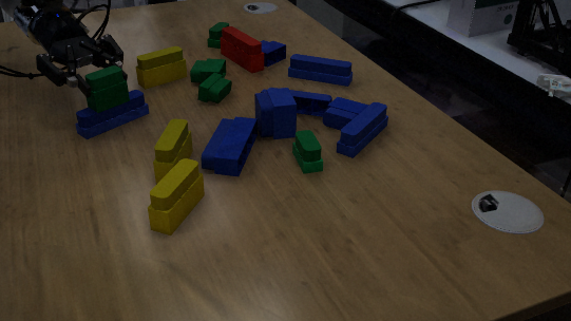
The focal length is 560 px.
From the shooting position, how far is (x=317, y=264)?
0.682 metres

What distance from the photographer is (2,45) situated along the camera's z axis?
1.249m

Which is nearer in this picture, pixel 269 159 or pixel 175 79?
pixel 269 159

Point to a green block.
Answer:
(113, 83)

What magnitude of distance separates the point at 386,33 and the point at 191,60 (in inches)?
19.70

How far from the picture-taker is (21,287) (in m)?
0.641

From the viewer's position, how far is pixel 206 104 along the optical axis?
102.6cm

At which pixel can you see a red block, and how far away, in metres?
(243, 54), 1.142 metres

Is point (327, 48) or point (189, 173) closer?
point (189, 173)

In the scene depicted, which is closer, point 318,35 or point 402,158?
point 402,158

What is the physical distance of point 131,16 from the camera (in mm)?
1423

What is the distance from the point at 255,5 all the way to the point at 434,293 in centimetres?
105.3

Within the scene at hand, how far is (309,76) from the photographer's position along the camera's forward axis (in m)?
1.110

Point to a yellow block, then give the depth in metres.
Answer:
(172, 191), 0.703 metres

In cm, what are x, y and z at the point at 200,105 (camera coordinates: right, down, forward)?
(-15.8, -10.3, 102.3)

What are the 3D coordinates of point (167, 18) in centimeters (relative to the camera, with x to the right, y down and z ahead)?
(-30.3, -36.4, 141.2)

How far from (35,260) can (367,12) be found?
104.7cm

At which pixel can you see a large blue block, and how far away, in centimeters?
[225, 146], 84.6 centimeters

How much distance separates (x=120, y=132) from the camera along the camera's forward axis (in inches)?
36.88

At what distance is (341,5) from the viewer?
5.057ft

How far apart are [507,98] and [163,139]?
0.653 metres
